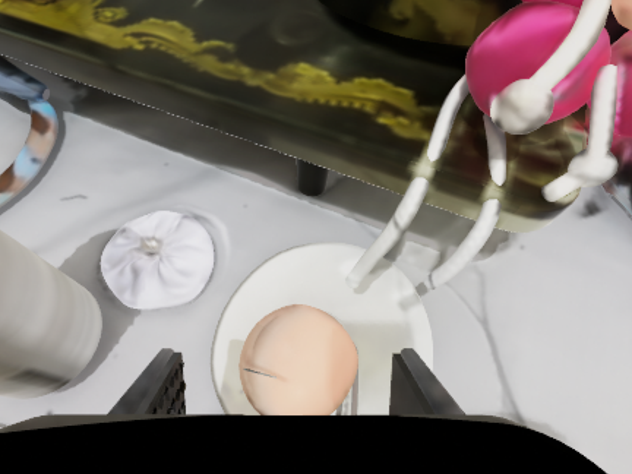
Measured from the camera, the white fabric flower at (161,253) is 17.7 cm away.
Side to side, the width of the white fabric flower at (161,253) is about 5.0 cm.
